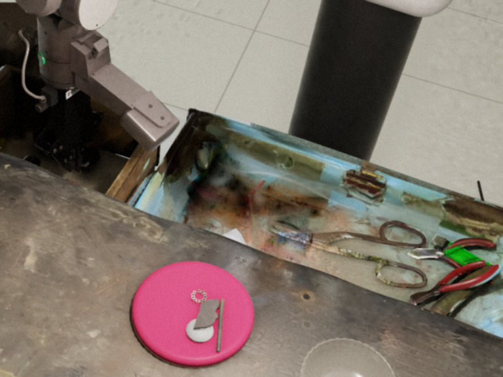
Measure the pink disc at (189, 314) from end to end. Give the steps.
Actual size ≈ 12.3 cm
Opposite edges: (131, 314), (253, 314)
Size in the image = 253 − 131 = 122 px
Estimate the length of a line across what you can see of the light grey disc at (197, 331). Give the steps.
Actual size ≈ 2.7 cm
Opposite edges: (186, 326), (211, 337)
Size in the image = √((211 − 186)² + (337 − 326)²) = 27 px
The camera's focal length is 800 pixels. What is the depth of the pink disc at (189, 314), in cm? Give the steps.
Distance = focal length × actual size ÷ size in the image = 800 × 12.3 ÷ 122 = 80.7 cm
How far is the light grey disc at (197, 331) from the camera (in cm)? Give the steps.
Distance = focal length × actual size ÷ size in the image = 800 × 2.7 ÷ 27 = 80.0 cm
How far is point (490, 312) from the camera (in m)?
0.979
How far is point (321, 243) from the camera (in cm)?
101.4
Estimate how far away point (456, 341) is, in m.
0.837
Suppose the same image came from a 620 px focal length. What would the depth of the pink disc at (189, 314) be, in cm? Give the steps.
Distance = focal length × actual size ÷ size in the image = 620 × 12.3 ÷ 122 = 62.5 cm
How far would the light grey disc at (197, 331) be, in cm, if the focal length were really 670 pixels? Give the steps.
Distance = focal length × actual size ÷ size in the image = 670 × 2.7 ÷ 27 = 67.0 cm
